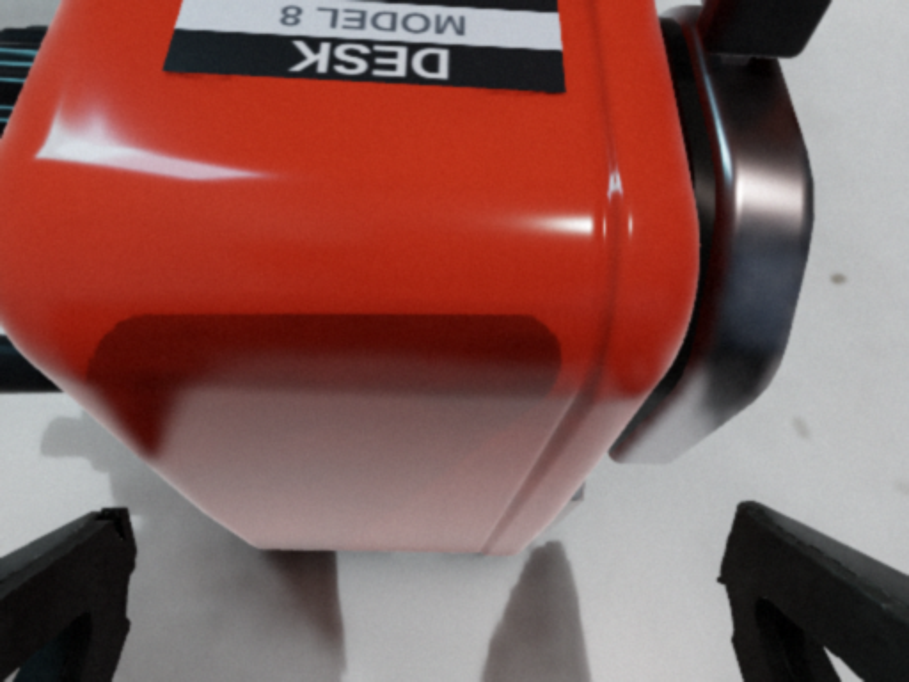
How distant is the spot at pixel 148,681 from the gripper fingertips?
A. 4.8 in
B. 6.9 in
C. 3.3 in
C
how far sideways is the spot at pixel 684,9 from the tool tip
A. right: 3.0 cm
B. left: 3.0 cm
A
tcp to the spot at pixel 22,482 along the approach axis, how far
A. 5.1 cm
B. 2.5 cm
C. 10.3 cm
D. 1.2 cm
A
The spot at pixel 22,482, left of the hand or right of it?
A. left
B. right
A
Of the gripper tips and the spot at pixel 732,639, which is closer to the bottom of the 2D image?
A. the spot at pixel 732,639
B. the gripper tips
A
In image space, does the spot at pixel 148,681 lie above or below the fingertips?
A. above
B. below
B
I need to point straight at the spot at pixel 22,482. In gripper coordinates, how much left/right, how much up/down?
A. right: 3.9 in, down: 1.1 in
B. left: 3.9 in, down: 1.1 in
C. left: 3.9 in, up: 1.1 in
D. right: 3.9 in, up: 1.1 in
B
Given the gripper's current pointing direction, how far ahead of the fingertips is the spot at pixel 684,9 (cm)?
1.0 cm
